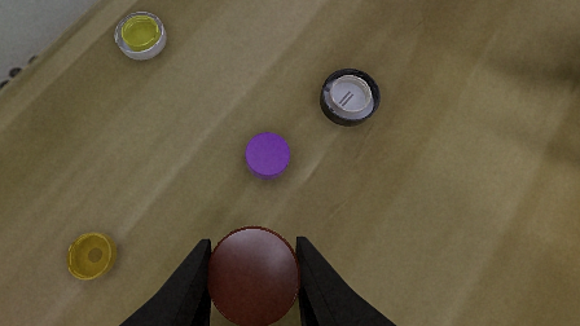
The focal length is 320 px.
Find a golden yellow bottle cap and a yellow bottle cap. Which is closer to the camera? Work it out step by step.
Golden yellow bottle cap: pixel (87, 259), depth ~ 21.8 cm
Yellow bottle cap: pixel (140, 32), depth ~ 27.1 cm
Compare the depths: 21.8 < 27.1
Closer: golden yellow bottle cap
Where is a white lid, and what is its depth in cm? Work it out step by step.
Pixel: (143, 56)
Opposite edges: (119, 47), (163, 25)
Span in pixels = sqrt((163 - 119)**2 + (47 - 25)**2) = 49 px
Physical span ~ 4.1 cm
Distance = focal length * physical span / span in pixels = 320 * 4.1 / 49 = 26.8 cm
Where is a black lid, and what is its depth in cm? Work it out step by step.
Pixel: (342, 73)
Opposite edges: (319, 97), (380, 97)
Span in pixels = 380 - 319 = 61 px
Physical span ~ 4.7 cm
Distance = focal length * physical span / span in pixels = 320 * 4.7 / 61 = 24.7 cm
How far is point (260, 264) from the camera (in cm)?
9.9
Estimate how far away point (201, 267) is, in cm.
8.7
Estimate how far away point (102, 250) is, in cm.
22.0
